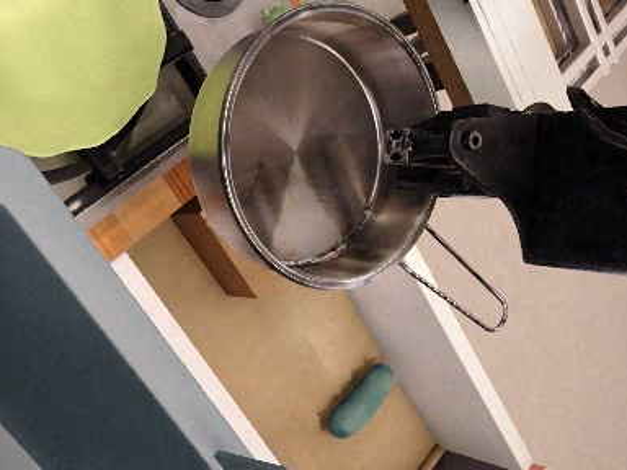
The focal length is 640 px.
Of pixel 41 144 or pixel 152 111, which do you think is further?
pixel 152 111

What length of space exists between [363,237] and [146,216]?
0.102 m

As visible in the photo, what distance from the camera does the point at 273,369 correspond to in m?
0.447

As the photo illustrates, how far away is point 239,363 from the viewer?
1.412 ft

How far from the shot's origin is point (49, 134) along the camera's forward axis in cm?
23.1

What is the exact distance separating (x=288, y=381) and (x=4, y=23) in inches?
11.97

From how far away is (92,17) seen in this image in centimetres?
24.5

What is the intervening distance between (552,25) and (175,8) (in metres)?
0.341

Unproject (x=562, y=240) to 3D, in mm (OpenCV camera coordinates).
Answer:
(73, 2, 192)

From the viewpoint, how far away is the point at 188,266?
0.405 m

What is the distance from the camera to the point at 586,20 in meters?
0.499

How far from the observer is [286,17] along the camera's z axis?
0.666 ft

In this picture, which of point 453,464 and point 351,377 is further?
point 453,464

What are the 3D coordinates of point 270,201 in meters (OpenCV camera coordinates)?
(-0.016, -0.013, 0.241)

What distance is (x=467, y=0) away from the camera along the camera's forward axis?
1.360 feet

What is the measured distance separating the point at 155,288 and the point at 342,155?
18.3 centimetres

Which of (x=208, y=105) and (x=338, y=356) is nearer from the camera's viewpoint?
(x=208, y=105)

